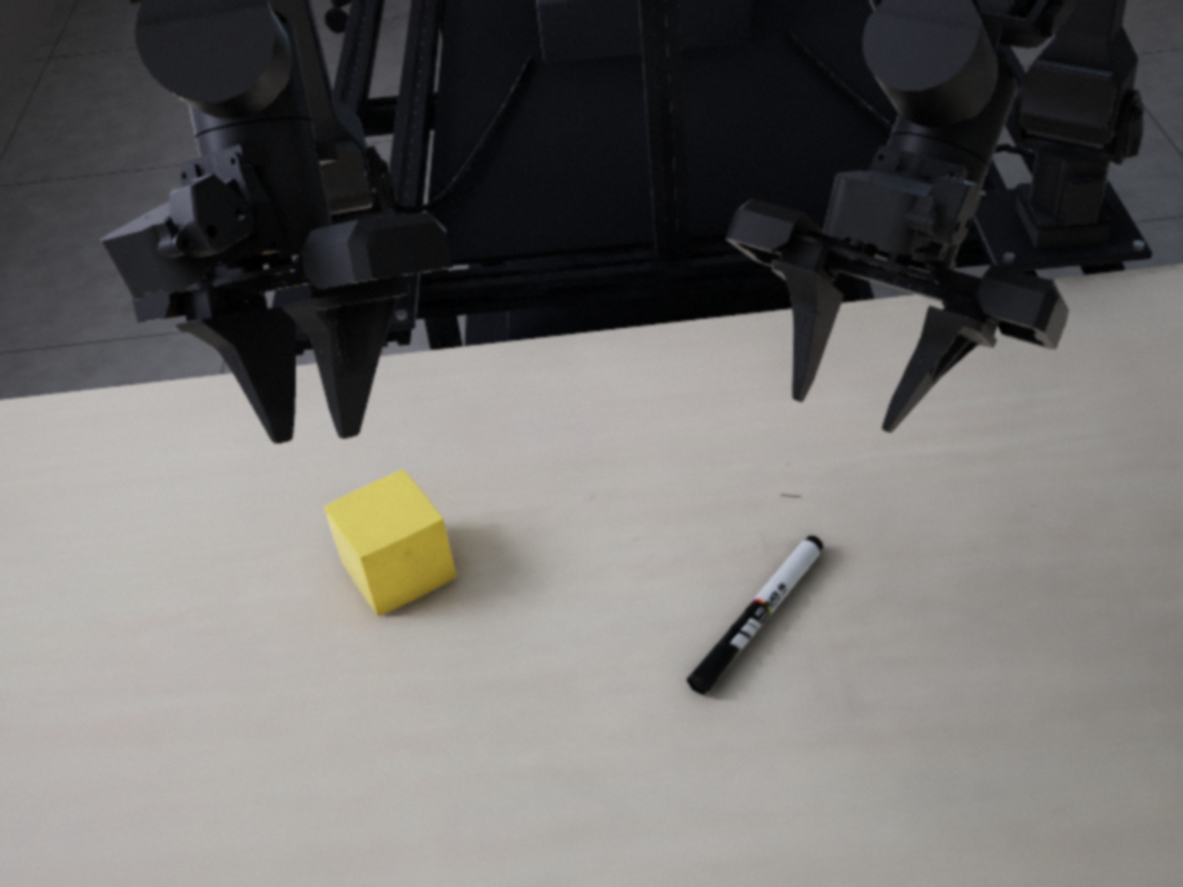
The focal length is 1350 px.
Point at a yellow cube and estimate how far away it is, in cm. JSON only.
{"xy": [405, 565], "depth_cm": 88.9}
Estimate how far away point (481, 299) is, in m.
1.214
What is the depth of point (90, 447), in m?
1.060
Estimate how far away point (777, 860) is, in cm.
74.8
